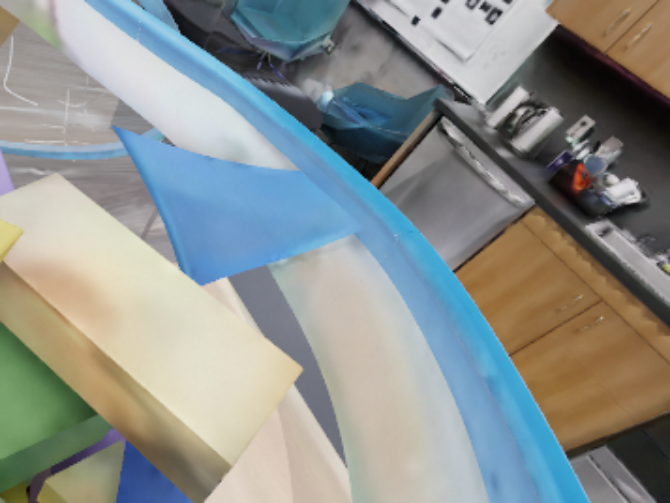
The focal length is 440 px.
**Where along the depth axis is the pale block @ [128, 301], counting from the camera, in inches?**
4

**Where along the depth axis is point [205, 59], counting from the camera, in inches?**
6

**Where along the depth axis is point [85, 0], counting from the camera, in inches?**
6

